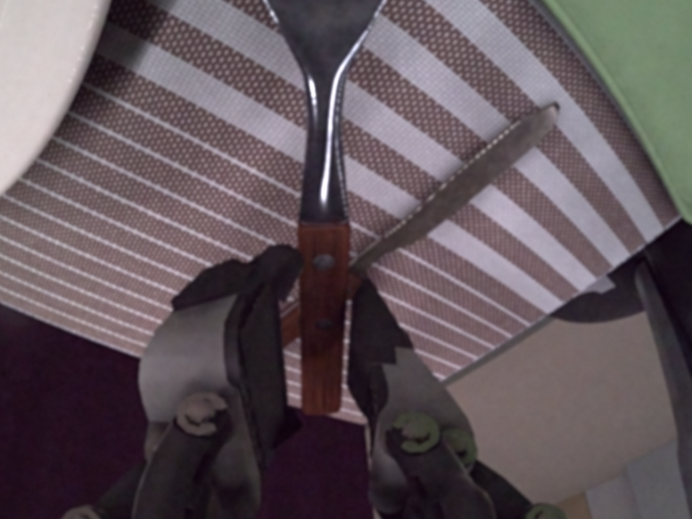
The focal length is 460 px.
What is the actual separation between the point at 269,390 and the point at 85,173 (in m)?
0.107

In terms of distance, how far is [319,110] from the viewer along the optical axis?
0.087 m

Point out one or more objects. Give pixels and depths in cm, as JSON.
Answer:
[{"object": "table knife", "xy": [490, 157], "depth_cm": 15.6}]

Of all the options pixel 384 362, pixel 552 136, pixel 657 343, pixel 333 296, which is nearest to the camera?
pixel 384 362

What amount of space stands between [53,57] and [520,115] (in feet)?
0.467

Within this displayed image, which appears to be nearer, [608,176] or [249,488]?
[249,488]

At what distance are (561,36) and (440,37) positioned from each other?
1.63 inches

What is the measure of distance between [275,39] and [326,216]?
59 millimetres

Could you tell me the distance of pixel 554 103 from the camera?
0.465 ft

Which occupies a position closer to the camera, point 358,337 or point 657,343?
point 358,337

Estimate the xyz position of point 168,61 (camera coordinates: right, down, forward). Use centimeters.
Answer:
(-5.3, -6.0, 12.4)

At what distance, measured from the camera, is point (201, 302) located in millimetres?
86

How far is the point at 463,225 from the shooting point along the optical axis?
7.23 inches

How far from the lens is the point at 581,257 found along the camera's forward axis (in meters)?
0.205

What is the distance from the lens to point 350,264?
0.612 ft

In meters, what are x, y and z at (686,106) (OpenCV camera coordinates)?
(0.134, -0.060, 0.140)

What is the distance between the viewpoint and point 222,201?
6.47 inches

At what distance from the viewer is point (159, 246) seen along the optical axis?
0.582 feet
